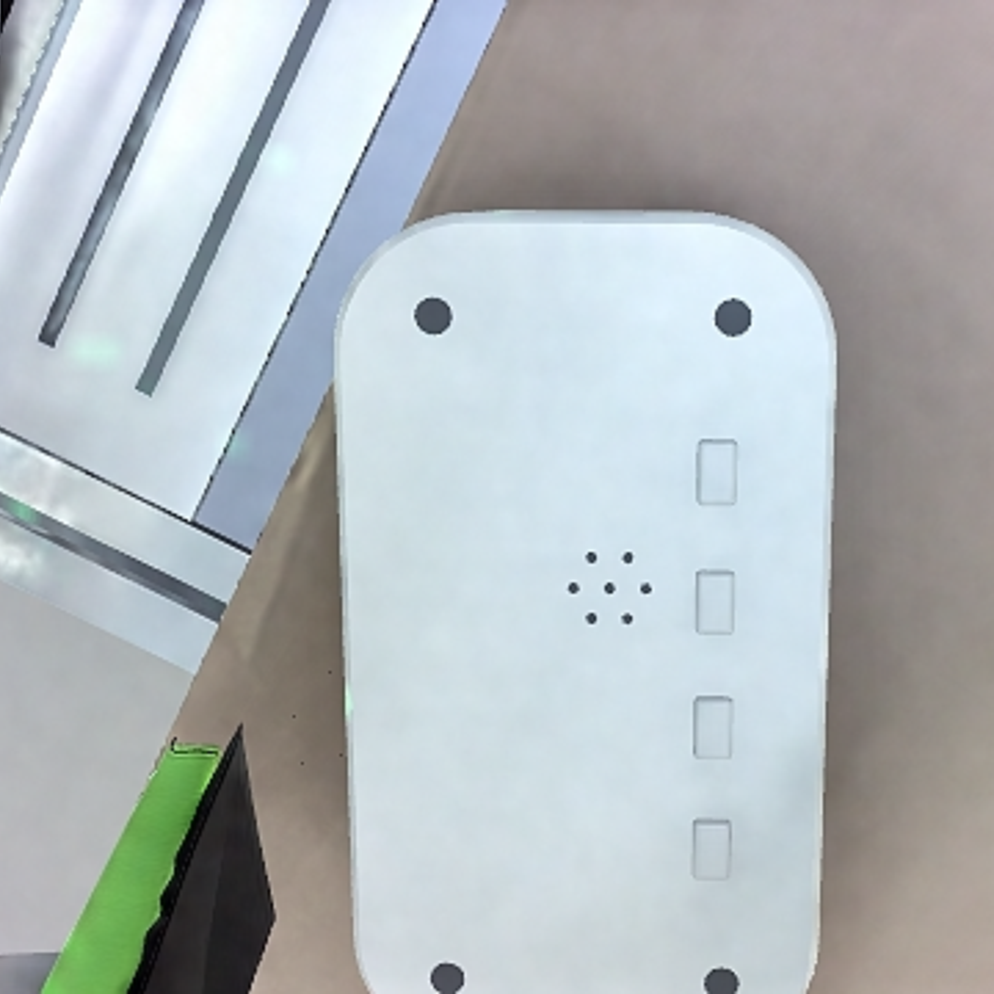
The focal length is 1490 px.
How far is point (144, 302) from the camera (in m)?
0.41
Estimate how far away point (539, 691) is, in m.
0.23
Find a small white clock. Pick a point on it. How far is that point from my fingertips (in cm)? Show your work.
Where the fingertips would meet: pixel (668, 754), depth: about 16.4 cm
Small white clock: pixel (517, 813), depth: about 23.4 cm
Forward = object depth - fingertip depth = 23.4 - 16.4 = 7.0 cm
Right of the fingertips: about -2.1 cm
Down from the fingertips: about 2.1 cm
Distance = sqrt(forward^2 + right^2 + down^2) = sqrt(7.0^2 + (-2.1)^2 + 2.1^2) = 7.6 cm
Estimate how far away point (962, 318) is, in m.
0.26
